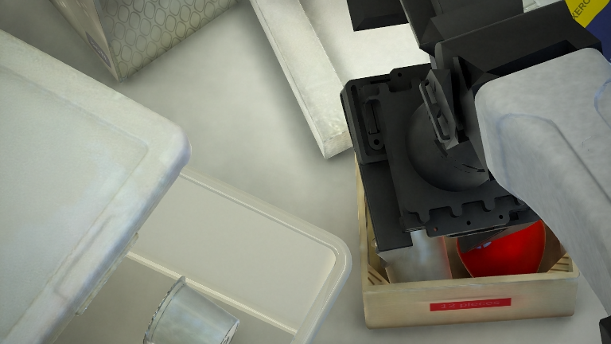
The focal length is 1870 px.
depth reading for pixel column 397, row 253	109.6 cm
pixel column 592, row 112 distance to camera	84.0 cm
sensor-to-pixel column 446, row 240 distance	120.7 cm
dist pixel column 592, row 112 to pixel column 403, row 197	23.4 cm
